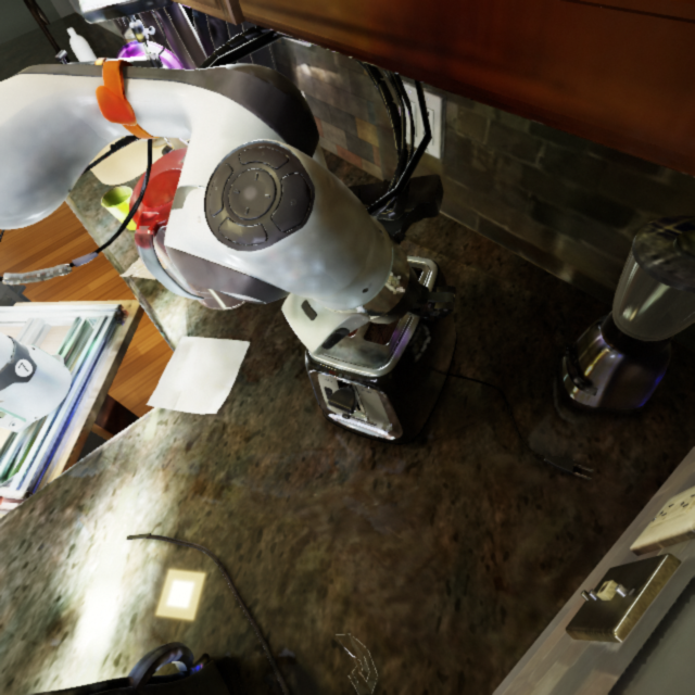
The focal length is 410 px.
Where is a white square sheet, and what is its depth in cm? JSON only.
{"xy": [197, 364], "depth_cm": 80.0}
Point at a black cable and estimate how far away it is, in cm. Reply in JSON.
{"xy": [248, 613], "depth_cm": 55.1}
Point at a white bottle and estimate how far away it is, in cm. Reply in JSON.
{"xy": [76, 41], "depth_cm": 157.5}
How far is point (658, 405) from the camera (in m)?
0.62
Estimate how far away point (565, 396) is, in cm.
64.3
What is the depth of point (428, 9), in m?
0.21
